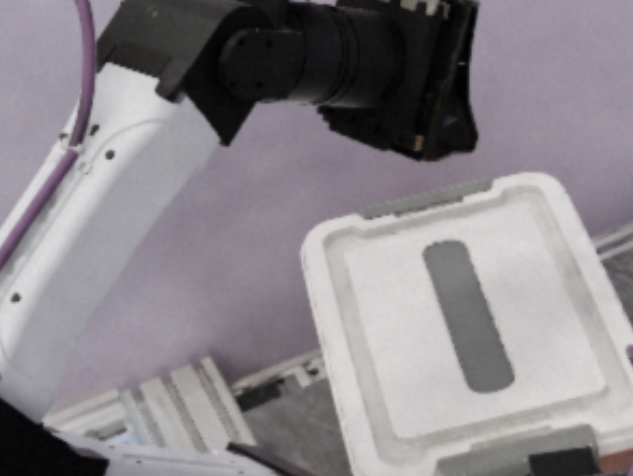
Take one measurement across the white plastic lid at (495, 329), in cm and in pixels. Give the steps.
Actual size ≈ 21.5 cm
Endpoints: (327, 372), (618, 299)
Apparent size = √((618 - 327)² + (372 - 299)²) = 300 px
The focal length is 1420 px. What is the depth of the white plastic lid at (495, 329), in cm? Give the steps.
Distance = focal length · actual size / apparent size = 1420 · 21.5 / 300 = 101.8 cm
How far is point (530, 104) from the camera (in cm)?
123.3
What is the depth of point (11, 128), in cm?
106.9
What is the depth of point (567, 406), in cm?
96.7
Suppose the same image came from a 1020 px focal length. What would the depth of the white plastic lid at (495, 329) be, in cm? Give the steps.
Distance = focal length · actual size / apparent size = 1020 · 21.5 / 300 = 73.1 cm
